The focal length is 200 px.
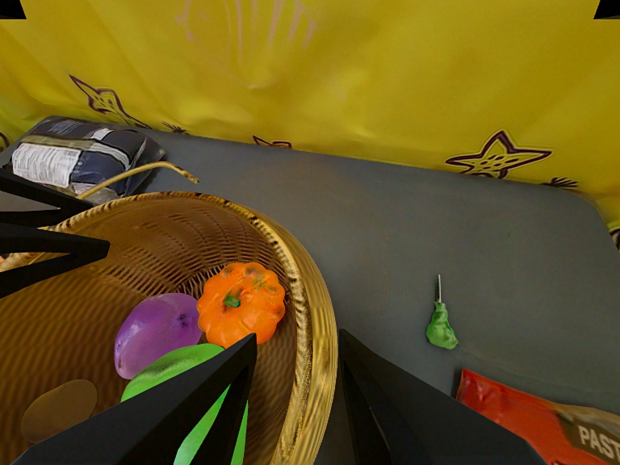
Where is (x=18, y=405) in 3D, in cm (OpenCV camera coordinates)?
(-20.7, 12.3, 14.1)

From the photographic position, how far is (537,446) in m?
0.15

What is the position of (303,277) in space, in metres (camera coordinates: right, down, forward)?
(-0.004, 0.028, 0.123)

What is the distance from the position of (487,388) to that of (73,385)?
13.80 inches

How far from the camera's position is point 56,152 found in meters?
0.29

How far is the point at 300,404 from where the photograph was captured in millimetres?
87

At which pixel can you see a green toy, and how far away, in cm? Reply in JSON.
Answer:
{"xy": [441, 328], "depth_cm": 20.1}

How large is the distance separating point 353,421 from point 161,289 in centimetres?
24.8

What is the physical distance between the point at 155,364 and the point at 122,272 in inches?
4.66

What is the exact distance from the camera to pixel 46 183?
293mm

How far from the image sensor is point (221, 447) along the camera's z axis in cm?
7.1

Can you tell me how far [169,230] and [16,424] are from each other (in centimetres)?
16.2

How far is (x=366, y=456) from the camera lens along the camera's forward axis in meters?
0.07

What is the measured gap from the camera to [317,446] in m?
0.10

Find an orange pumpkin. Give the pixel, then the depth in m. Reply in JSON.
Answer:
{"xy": [255, 302], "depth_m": 0.176}

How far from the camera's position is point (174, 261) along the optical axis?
0.24m

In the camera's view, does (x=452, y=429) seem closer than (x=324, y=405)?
Yes

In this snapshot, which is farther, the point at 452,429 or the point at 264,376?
the point at 264,376

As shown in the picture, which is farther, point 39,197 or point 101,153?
point 101,153
